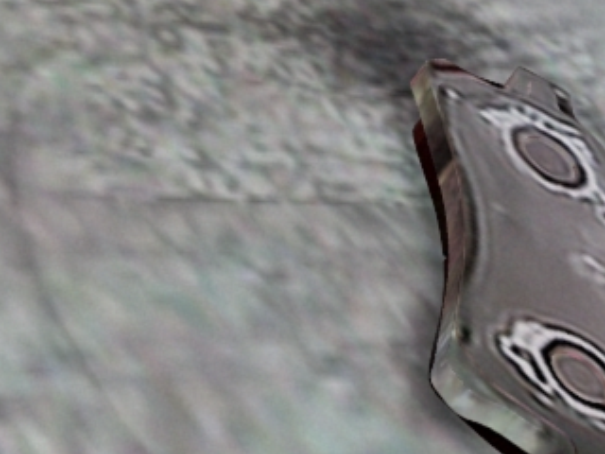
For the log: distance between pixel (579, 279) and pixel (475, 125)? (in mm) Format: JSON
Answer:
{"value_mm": 40}
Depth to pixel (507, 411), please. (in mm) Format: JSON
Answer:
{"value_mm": 469}
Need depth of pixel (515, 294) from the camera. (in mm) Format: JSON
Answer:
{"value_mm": 496}
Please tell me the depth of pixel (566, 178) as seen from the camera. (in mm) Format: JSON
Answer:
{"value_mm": 540}
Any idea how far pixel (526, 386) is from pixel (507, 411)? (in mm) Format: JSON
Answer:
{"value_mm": 8}
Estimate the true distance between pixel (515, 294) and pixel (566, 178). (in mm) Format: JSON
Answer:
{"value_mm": 50}
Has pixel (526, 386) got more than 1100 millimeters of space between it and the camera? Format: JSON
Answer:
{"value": false}
